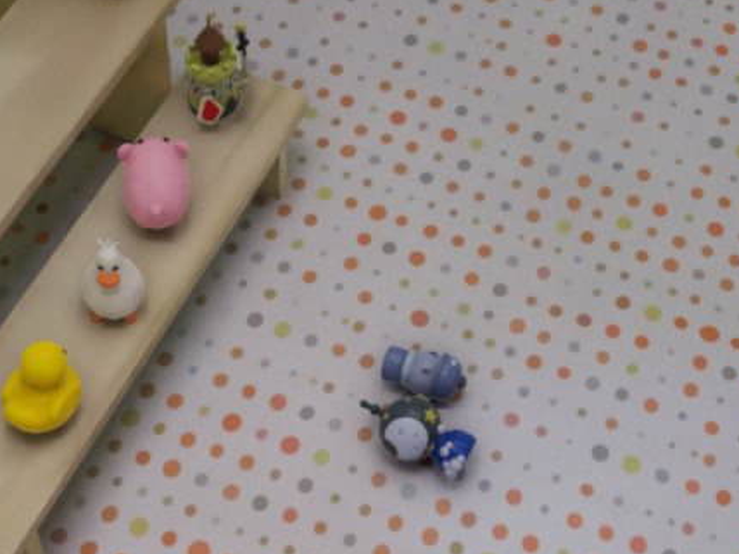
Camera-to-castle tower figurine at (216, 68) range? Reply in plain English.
Somewhere near 0.743m.
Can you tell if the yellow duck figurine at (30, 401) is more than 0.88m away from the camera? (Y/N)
N
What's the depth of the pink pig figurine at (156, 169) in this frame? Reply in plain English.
It's 0.707m away.
